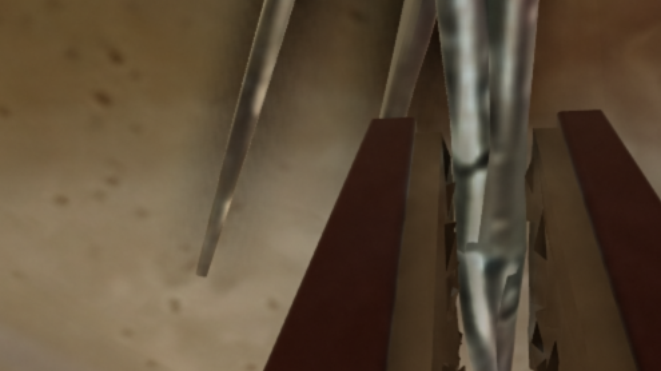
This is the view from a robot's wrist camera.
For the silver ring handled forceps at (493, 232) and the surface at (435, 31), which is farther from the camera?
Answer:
The surface at (435, 31)
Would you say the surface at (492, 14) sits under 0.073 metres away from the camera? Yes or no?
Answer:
Yes
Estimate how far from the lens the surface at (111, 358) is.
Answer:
13.0 centimetres
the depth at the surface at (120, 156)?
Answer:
10.9 centimetres
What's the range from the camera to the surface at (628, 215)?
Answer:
4.7 centimetres
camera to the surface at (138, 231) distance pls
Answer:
11.6 centimetres
